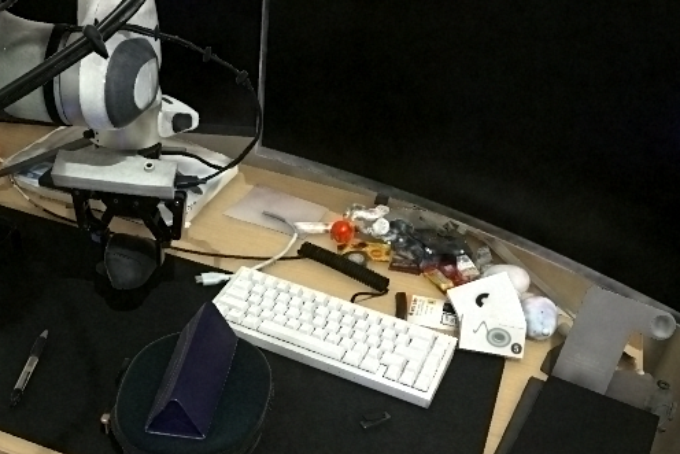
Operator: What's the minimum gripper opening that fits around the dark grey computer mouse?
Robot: ~7 cm
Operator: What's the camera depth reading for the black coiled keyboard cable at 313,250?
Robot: ~117 cm
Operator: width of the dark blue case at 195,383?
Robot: ~7 cm
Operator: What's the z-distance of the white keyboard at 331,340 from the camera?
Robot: ~98 cm
